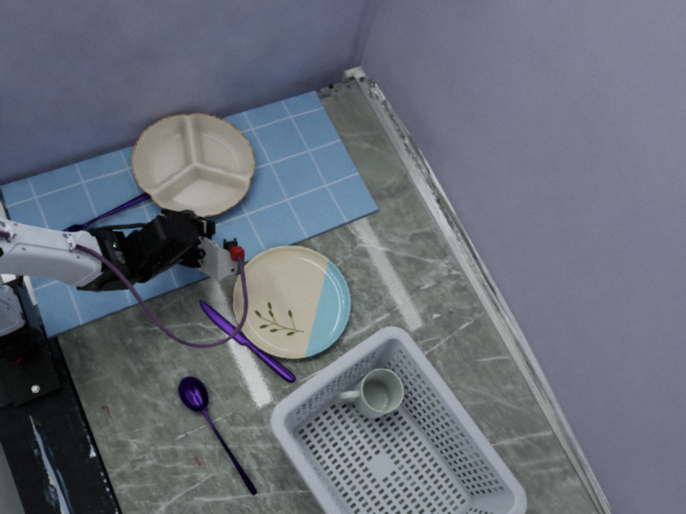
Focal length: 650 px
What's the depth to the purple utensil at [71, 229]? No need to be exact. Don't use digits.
forty-five inches

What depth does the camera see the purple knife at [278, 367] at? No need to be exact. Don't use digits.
forty-four inches

